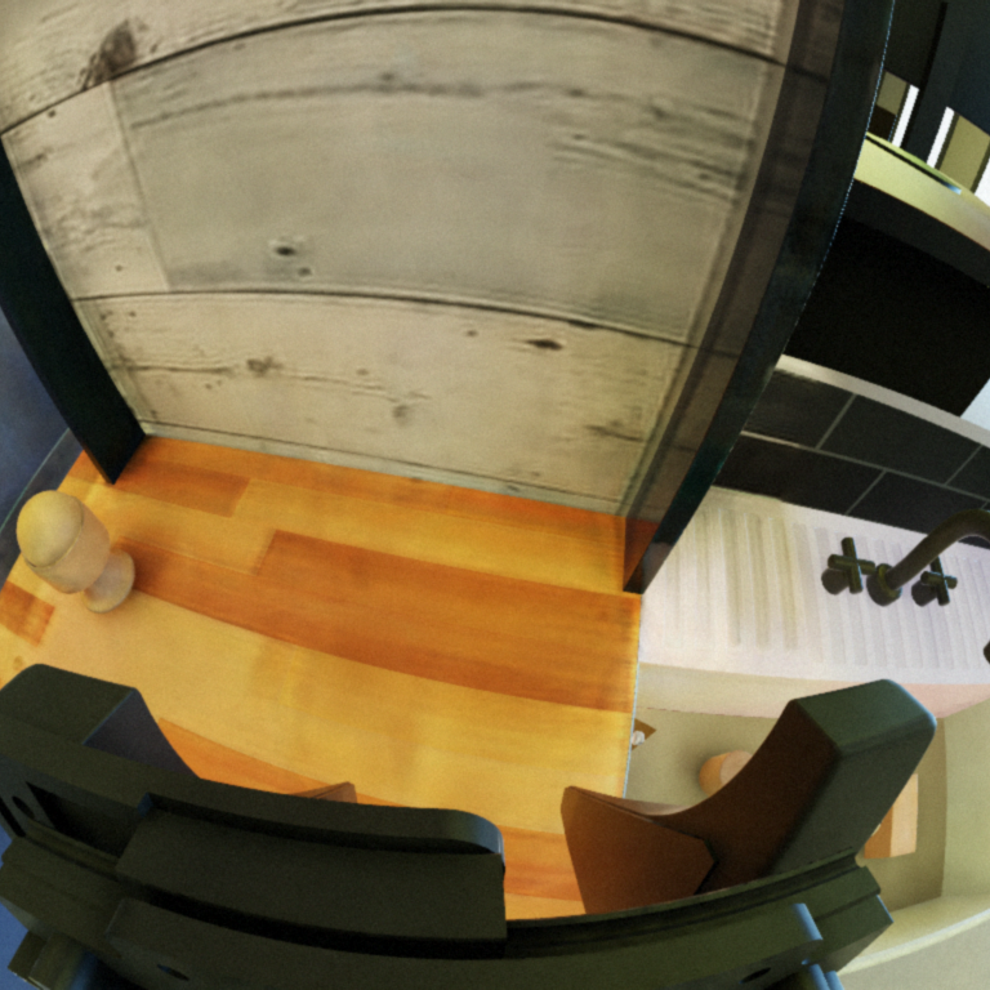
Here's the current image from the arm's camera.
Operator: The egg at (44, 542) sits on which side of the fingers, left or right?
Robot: Left
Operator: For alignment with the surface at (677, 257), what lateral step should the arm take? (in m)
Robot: 0.074 m right
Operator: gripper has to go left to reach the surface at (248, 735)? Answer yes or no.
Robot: Yes
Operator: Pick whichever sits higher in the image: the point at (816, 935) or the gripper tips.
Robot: The gripper tips
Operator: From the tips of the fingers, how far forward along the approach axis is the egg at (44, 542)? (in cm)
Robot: 6.1 cm
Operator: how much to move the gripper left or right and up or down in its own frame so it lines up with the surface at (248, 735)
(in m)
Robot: 0.100 m left and 0.034 m down
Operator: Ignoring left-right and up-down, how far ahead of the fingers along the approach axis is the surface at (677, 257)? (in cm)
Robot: 5.6 cm
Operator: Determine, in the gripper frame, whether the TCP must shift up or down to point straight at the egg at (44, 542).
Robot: Up
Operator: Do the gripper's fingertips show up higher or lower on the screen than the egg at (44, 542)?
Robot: Lower
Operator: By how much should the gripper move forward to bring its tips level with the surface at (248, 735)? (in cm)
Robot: 5.7 cm
